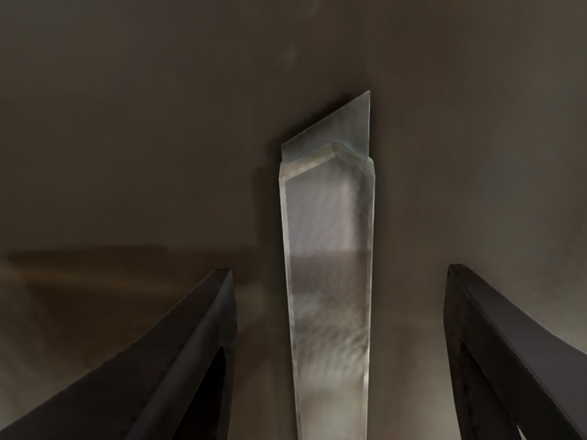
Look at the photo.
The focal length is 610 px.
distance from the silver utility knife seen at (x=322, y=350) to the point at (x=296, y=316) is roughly 13 mm
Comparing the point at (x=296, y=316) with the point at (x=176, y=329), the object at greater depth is the point at (x=296, y=316).
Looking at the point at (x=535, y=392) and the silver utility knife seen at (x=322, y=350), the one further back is the silver utility knife seen at (x=322, y=350).
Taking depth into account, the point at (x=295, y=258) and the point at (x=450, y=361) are 37 mm apart.
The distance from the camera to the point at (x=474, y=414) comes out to 101 mm.
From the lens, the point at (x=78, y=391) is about 72 mm away.
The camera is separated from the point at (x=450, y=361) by 114 mm.
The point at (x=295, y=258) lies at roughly 127 mm from the camera.
